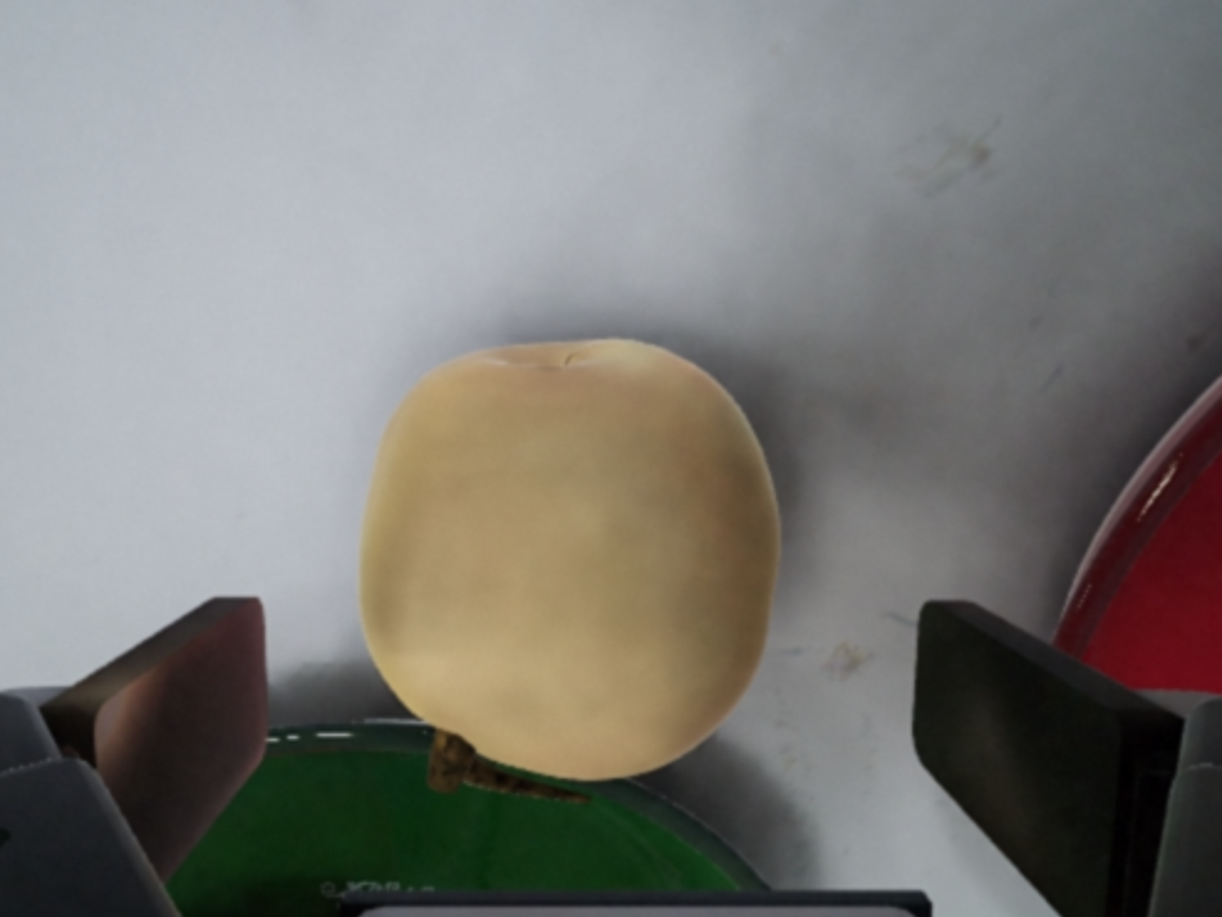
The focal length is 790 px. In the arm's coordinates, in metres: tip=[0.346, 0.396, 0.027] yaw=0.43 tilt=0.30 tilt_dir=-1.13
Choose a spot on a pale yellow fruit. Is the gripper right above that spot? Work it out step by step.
Pale yellow fruit: pixel (581, 472)
Spot straight below the gripper: (589, 610)
Offset right in the image ≈ -0.002 m
Offset up in the image ≈ 0.021 m
Image right, in the arm's axes = (cos(yaw), sin(yaw)) = (cos(0.43), sin(0.43)) = (0.909, 0.417)
Image up, in the arm's axes = (-sin(yaw), cos(yaw)) = (-0.417, 0.909)
Move = offset right × image right + offset up × image up = -0.002 × (0.909, 0.417) + 0.021 × (-0.417, 0.909) = (-0.011, 0.018) m
Goal = tip + move = (0.346, 0.396) + (-0.011, 0.018) = (0.335, 0.414) m
Distance to move = √((-0.011)² + 0.018²) = 0.021 m
Lined up (within 0.02 m)? 0.021 ≥ 0.02, so no
